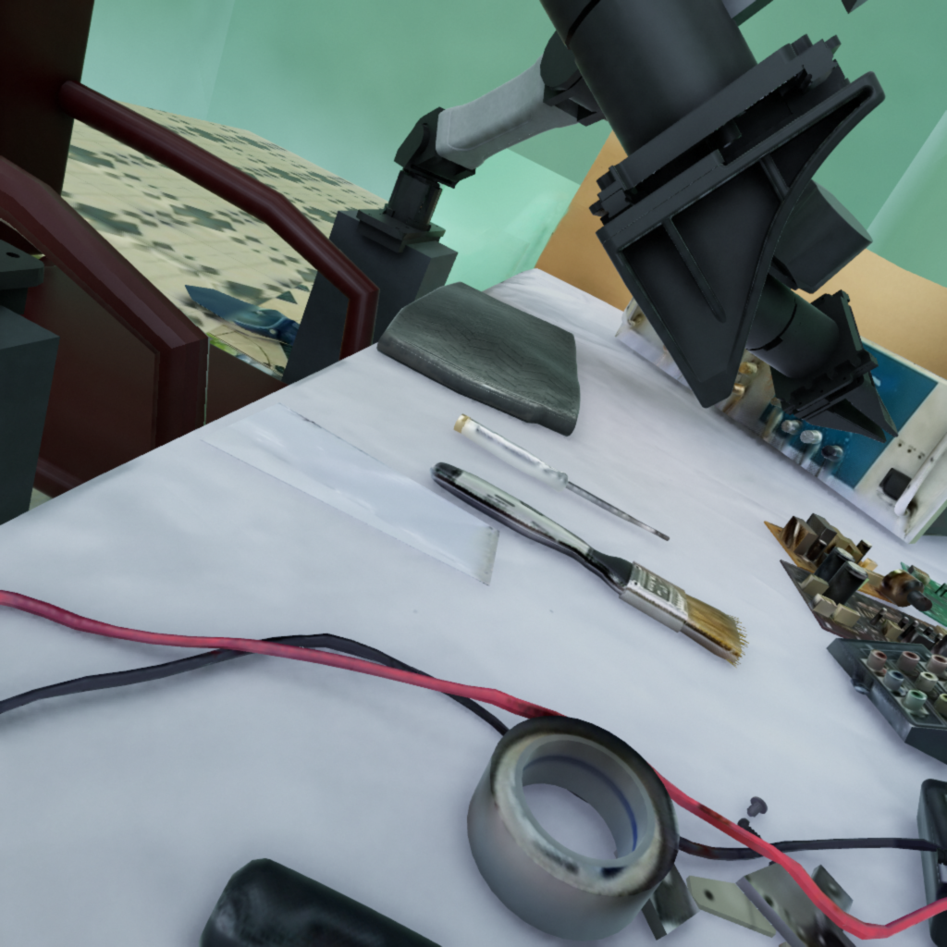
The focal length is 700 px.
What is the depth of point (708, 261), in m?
0.27
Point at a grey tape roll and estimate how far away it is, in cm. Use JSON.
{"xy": [512, 854], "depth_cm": 17.8}
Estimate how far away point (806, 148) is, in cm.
25.0
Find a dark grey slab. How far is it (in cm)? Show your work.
Pixel: (516, 383)
Endpoints: (400, 310), (580, 393)
Size in pixels = √((580 - 400)² + (393 - 310)²) = 198 px
Physical size ≈ 16.5 cm
Depth = focal length · physical size / size in pixels = 700 · 16.5 / 198 = 58.3 cm
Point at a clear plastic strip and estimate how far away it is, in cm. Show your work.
Pixel: (279, 457)
Endpoints: (239, 420), (496, 551)
Size in pixels = √((496 - 239)² + (551 - 420)²) = 288 px
Physical size ≈ 13.9 cm
Depth = focal length · physical size / size in pixels = 700 · 13.9 / 288 = 33.8 cm
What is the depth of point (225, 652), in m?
0.21
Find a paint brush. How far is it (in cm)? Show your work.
Pixel: (641, 594)
Endpoints: (433, 463), (740, 644)
Size in pixels = √((740 - 433)² + (644 - 463)²) = 356 px
Physical size ≈ 17.6 cm
Depth = focal length · physical size / size in pixels = 700 · 17.6 / 356 = 34.6 cm
